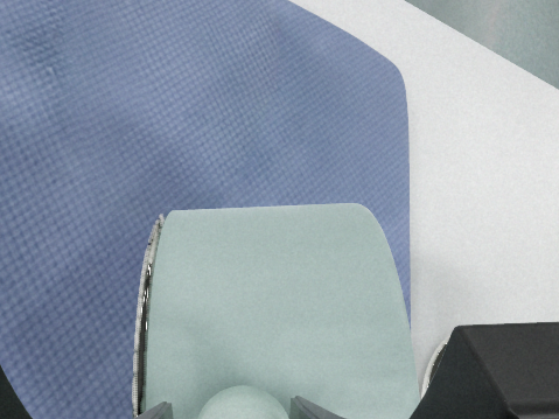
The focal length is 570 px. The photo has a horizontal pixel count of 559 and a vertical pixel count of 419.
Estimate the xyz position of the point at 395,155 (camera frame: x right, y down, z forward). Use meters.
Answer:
(0.113, -0.052, 0.562)

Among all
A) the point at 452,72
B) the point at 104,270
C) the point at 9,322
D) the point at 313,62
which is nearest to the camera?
the point at 9,322

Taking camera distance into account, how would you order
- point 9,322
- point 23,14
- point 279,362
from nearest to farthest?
point 279,362 → point 9,322 → point 23,14

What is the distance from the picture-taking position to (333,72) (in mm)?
555

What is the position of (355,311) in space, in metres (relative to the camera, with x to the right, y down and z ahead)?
(0.025, 0.034, 0.188)

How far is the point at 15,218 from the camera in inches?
14.09

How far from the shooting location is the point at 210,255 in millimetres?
204

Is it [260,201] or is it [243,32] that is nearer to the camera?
[260,201]

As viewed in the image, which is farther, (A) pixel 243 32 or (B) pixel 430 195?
(B) pixel 430 195

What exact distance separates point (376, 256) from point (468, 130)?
0.505 metres

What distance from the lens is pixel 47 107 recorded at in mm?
393

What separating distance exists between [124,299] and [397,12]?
474 millimetres

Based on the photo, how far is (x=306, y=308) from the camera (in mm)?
188

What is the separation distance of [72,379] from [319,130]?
0.983 ft

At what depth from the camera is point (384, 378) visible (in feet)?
0.586

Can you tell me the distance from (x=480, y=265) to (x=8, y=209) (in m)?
0.455

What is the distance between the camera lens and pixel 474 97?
0.689 m

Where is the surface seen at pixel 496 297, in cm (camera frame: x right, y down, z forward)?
(22.3, 9.0, 59.5)

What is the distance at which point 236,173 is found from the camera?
45.8 centimetres

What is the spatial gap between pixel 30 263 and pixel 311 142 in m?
0.261

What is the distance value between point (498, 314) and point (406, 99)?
24.0cm

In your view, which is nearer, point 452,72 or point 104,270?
point 104,270

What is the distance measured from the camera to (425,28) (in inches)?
26.92
